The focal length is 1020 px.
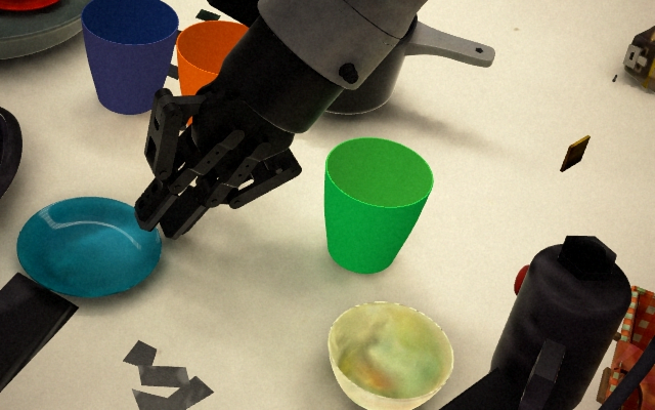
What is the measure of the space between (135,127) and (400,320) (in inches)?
11.66

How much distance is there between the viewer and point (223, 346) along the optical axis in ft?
2.263

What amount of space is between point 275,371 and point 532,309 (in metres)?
0.375

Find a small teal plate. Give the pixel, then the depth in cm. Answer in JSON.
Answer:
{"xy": [93, 253], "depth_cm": 73.2}

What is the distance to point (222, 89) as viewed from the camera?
676mm

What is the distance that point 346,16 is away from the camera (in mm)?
637

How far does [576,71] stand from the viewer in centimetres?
101.5

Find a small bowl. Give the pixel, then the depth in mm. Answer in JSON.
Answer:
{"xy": [404, 351], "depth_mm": 698}

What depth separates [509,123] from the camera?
93.2 cm

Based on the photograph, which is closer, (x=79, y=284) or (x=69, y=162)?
(x=79, y=284)

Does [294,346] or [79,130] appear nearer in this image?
[294,346]

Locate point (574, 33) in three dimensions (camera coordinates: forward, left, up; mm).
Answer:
(1070, -258, 179)

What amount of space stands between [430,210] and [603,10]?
1.384ft

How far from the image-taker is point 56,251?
72.8cm

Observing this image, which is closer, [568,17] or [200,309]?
[200,309]

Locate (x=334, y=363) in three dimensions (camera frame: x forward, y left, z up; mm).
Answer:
(644, -4, -99)

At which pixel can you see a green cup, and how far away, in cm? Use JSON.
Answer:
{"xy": [372, 221], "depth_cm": 70.9}

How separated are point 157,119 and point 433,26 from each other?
0.441 meters

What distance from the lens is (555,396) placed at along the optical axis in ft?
1.121

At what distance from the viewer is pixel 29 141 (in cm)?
81.6
